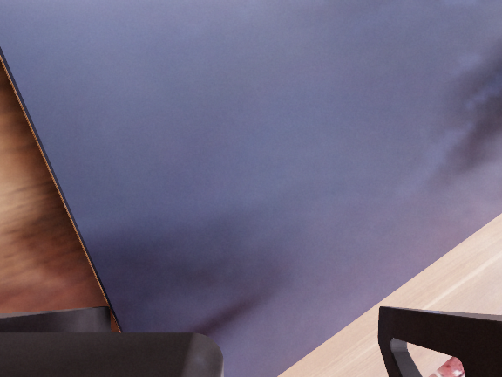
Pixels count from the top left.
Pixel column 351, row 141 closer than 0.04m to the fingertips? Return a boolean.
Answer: false
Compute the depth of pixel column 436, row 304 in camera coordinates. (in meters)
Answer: 0.453
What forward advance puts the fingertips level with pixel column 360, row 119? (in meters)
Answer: 0.031
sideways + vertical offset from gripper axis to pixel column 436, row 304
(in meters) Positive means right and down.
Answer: (+0.196, +0.113)
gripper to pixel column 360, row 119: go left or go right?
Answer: right
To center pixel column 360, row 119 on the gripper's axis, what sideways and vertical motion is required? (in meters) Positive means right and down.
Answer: (+0.049, -0.076)
